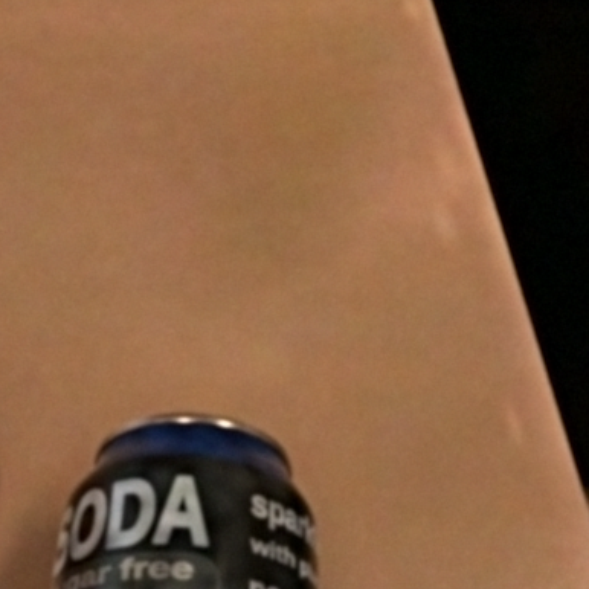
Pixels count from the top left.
distance from camera to the spot at pixel (159, 409): 10.8 in
Euclidean the spot at pixel (251, 498)–the spot at pixel (444, 106): 10.9 in
the spot at pixel (444, 106) distance from viewpoint: 16.2 in
